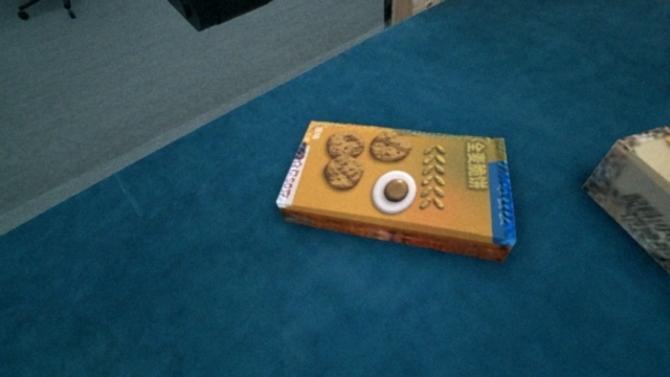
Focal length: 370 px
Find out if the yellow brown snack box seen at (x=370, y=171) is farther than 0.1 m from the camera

Yes

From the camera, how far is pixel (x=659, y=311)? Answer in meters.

0.200 m

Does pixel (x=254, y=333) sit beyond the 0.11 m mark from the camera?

Yes

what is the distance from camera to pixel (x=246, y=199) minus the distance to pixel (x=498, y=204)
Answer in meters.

0.048 m

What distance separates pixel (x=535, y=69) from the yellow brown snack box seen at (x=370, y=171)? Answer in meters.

0.211 m

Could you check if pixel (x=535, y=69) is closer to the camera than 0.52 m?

Yes

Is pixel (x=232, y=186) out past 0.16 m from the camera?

Yes

